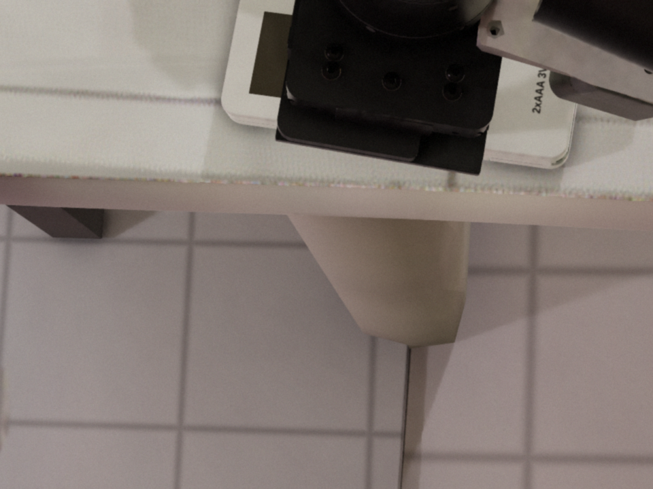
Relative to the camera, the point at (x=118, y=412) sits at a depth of 179 cm.
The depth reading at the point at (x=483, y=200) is 65 cm.
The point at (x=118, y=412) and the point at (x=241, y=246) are 23 cm apart.
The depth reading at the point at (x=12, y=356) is 182 cm.
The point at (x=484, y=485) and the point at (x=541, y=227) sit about 30 cm from each other.
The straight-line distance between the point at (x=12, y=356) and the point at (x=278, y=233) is 33 cm.
